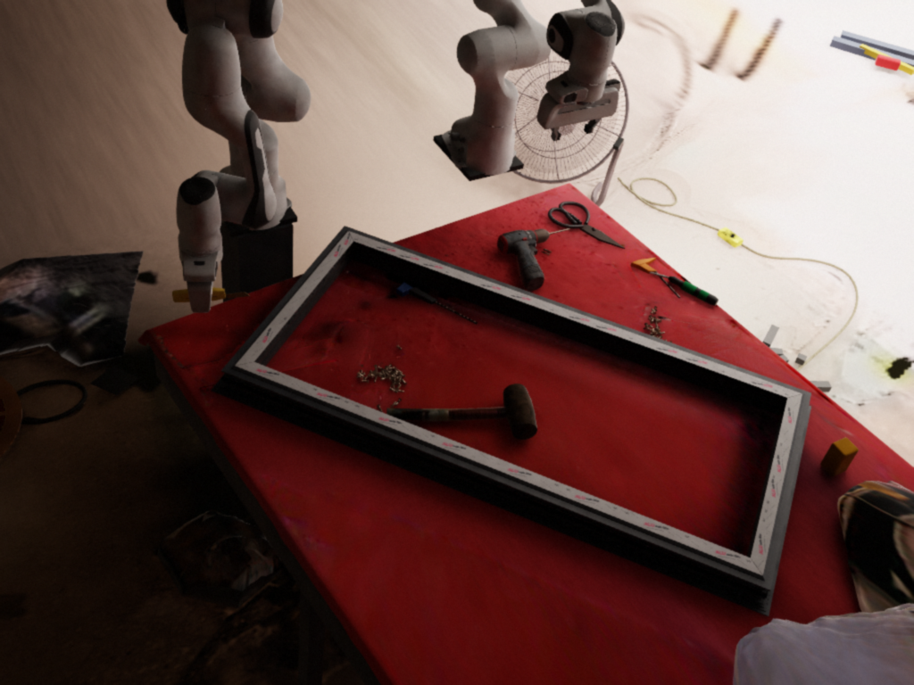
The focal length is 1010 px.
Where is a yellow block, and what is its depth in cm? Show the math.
Position in the image: (846, 453)
Edges: (828, 473), (849, 439)
Size in pixels = √((849 − 828)² + (473 − 439)²) = 40 px
Real size ≈ 8.4 cm
Distance = focal length × real size / size in pixels = 1010 × 8.4 / 40 = 212.1 cm
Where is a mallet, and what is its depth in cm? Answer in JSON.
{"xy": [511, 409], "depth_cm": 211.3}
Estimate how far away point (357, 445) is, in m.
2.055
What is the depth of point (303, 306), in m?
2.291
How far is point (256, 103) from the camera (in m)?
2.191
